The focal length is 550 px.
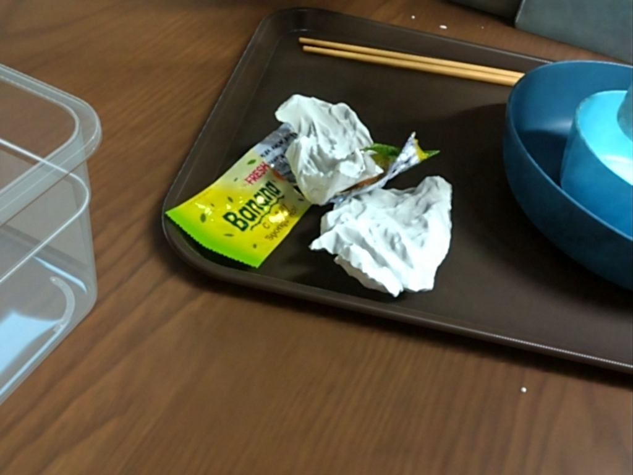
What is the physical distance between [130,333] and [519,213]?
0.240 metres

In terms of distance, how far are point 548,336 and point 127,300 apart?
0.213m

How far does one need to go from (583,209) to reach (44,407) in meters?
0.265

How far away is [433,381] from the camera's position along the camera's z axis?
0.260 m

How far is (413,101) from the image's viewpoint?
41.6cm

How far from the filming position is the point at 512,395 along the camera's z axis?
0.857ft

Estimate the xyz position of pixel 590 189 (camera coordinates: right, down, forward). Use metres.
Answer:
(0.160, -0.028, 0.321)

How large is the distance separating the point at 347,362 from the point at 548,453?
0.097 meters

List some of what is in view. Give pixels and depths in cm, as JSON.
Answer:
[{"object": "crumpled white tissue", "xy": [404, 245], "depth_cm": 27.5}]

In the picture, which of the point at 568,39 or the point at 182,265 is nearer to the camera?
the point at 182,265

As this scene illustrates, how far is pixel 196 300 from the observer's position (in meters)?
0.272

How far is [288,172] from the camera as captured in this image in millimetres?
323

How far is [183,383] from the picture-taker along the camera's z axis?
242 millimetres

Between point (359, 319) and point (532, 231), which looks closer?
point (359, 319)

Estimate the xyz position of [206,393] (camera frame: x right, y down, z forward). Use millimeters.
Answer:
(-48, 68, 240)

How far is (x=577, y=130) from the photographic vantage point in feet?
1.065

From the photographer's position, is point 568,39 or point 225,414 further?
point 568,39

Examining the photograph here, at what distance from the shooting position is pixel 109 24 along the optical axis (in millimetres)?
435
